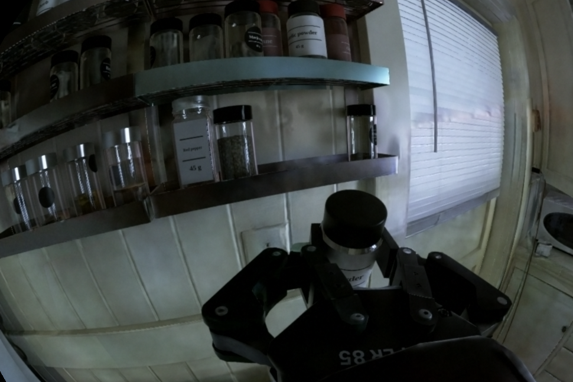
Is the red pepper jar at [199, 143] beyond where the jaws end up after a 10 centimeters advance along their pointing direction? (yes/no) no
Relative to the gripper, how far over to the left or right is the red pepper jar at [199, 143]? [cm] 13.5 to the left
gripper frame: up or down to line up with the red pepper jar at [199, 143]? up
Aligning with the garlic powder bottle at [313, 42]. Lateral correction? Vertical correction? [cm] 2.3 to the left, 18.3 up
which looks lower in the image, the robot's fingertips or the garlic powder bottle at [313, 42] the robot's fingertips
